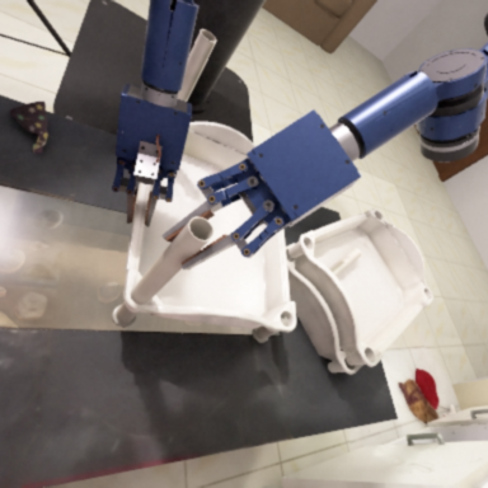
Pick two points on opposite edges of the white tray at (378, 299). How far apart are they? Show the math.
Actual size ≈ 28.7 cm
Opposite edges: (336, 222), (399, 335)
Size in pixels = √((399 - 336)² + (335 - 222)²) = 129 px
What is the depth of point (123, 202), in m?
0.587
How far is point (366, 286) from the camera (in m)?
0.816
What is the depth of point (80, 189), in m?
0.550
